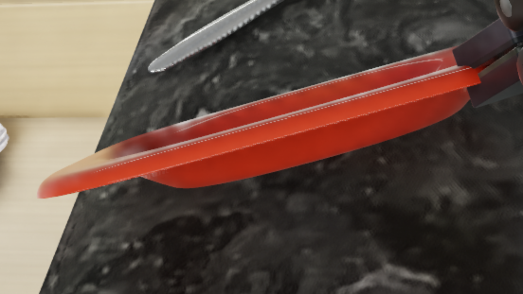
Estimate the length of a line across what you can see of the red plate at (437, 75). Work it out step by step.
Physical size ≈ 11.2 cm
Edges: (43, 198), (478, 77)
Size in pixels = sqrt((478 - 43)^2 + (198 - 77)^2) = 452 px
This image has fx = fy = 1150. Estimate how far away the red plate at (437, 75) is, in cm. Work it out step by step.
Distance from the camera = focal length * physical size / size in pixels = 1150 * 11.2 / 452 = 28.5 cm
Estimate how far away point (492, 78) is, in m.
0.26
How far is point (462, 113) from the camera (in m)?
0.41
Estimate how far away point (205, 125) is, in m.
0.40
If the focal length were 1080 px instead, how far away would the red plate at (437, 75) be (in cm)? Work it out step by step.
Distance from the camera = focal length * physical size / size in pixels = 1080 * 11.2 / 452 = 26.8 cm
